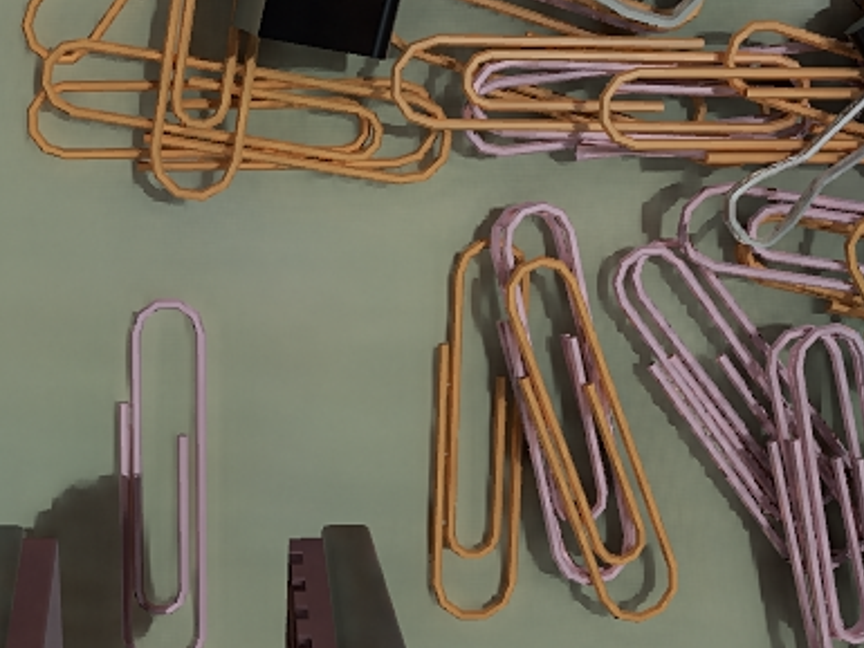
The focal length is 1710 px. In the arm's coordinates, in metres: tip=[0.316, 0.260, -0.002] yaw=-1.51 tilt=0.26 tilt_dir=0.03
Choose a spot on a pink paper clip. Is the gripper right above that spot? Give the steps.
Pink paper clip: pixel (131, 413)
Going straight down, the gripper lands at: (174, 472)
Error right in the image ≈ -0.005 m
Error up in the image ≈ 0.007 m
Image right, in the arm's axes = (cos(yaw), sin(yaw)) = (cos(-1.51), sin(-1.51)) = (0.061, -0.998)
Image up, in the arm's axes = (-sin(yaw), cos(yaw)) = (0.998, 0.061)
Move = error right × image right + error up × image up = -0.005 × (0.061, -0.998) + 0.007 × (0.998, 0.061) = (0.007, 0.005) m
New position = tip + move = (0.316, 0.260) + (0.007, 0.005) = (0.323, 0.265) m
Length of the move = √(0.007² + 0.005²) = 0.009 m
Lined up (within 0.02 m)? 0.009 < 0.02, so yes
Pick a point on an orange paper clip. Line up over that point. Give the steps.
Orange paper clip: pixel (490, 543)
Going straight down, the gripper lands at: (174, 472)
Error right in the image ≈ 0.039 m
Error up in the image ≈ -0.009 m
Image right, in the arm's axes = (cos(yaw), sin(yaw)) = (cos(-1.51), sin(-1.51)) = (0.061, -0.998)
Image up, in the arm's axes = (-sin(yaw), cos(yaw)) = (0.998, 0.061)
Move = error right × image right + error up × image up = 0.039 × (0.061, -0.998) + (-0.009) × (0.998, 0.061) = (-0.007, -0.039) m
New position = tip + move = (0.316, 0.260) + (-0.007, -0.039) = (0.309, 0.221) m
Length of the move = √((-0.007)² + (-0.039)²) = 0.040 m
Lined up before the move (within 0.02 m)? 0.040 ≥ 0.02, so no
